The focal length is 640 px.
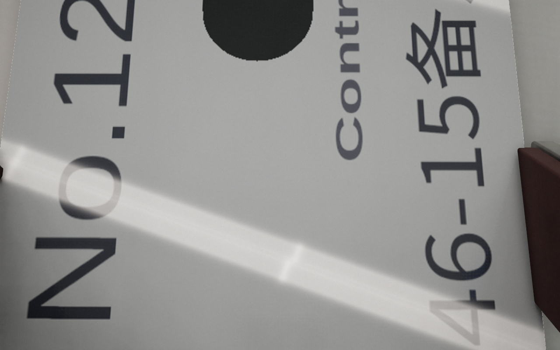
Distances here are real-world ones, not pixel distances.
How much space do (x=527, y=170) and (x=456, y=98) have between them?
0.01 m

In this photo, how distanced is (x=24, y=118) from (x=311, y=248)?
0.05 m

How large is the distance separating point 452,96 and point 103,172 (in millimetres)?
54

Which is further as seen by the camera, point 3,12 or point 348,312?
point 3,12

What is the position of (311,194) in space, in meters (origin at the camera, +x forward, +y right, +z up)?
(0.094, 0.005, -0.003)

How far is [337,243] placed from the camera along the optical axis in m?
0.09

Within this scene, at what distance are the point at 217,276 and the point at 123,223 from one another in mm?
16

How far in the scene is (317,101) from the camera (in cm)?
9.8

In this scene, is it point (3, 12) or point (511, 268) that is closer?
point (511, 268)

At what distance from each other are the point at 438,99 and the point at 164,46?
0.04 metres

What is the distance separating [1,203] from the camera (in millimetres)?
94

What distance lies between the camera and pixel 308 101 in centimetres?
9.8

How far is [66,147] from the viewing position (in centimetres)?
9.6

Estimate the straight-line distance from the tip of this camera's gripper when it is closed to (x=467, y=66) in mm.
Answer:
39

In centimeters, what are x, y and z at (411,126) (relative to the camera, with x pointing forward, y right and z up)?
(9.7, 2.0, 0.7)

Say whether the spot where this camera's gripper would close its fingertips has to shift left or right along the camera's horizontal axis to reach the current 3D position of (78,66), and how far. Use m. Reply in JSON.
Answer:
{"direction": "left", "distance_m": 0.029}

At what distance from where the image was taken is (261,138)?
97 millimetres

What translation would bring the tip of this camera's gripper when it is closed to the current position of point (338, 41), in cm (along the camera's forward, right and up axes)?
(0.2, 1.2, 2.6)

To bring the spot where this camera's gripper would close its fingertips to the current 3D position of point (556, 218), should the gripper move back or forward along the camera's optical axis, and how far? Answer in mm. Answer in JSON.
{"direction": "back", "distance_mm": 17}

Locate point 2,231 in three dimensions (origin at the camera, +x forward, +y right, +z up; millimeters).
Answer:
(93, -40, -8)

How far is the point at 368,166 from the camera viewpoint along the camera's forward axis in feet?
0.31

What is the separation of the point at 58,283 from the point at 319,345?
3.8 cm

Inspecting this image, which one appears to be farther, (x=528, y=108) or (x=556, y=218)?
(x=528, y=108)

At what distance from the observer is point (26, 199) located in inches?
3.70

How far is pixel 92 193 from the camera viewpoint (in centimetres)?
9.4
